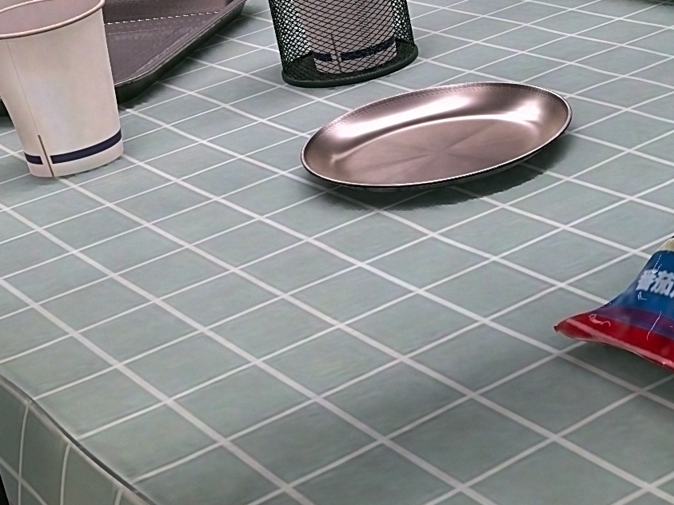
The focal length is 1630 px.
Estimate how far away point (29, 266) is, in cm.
77.5
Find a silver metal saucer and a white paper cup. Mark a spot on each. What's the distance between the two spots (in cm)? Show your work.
Silver metal saucer: pixel (389, 138), depth ≈ 86.4 cm
White paper cup: pixel (70, 123), depth ≈ 88.8 cm
Offset in the image plane ≈ 17.6 cm
Depth offset = 88.8 - 86.4 = 2.4 cm
Total distance = √(offset in the image plane² + depth offset²) = √(17.6² + 2.4²) = 17.8 cm
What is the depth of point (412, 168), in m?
0.81
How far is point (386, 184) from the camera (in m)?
0.77
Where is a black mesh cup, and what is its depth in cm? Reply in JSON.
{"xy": [301, 65], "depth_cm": 102.5}
